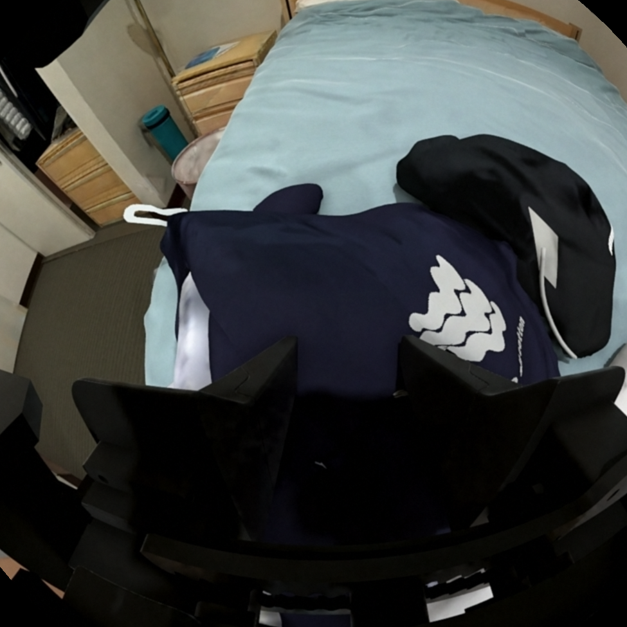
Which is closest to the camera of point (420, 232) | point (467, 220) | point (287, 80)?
point (420, 232)

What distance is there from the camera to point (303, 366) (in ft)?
0.345

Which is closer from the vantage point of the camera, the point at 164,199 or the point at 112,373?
the point at 112,373

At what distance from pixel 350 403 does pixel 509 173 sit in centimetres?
19.3

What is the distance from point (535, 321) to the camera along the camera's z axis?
131 millimetres

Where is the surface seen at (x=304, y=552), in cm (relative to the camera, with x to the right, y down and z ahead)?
(-0.2, 3.8, 3.3)

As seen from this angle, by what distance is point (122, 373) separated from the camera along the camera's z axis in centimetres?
113.3

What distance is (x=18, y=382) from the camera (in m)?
0.029

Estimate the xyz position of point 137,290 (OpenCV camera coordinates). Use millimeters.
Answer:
(-936, -120, 1292)

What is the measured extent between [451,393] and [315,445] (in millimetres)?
57

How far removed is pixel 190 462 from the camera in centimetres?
3.9

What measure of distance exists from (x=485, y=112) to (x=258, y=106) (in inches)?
13.76

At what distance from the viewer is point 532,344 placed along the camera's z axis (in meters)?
0.118

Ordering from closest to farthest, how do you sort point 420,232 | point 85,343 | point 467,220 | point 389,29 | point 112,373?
1. point 420,232
2. point 467,220
3. point 389,29
4. point 112,373
5. point 85,343

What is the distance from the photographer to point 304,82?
1.177 feet

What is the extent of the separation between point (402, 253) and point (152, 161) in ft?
5.131

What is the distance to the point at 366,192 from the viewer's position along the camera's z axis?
0.820 feet

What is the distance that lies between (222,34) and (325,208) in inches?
66.37

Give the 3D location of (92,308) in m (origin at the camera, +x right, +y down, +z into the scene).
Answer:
(-1.320, -0.028, 1.319)

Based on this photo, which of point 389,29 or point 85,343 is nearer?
point 389,29

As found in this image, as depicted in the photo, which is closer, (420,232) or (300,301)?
(300,301)

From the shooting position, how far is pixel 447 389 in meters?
0.068

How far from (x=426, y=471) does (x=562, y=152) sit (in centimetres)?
45.3
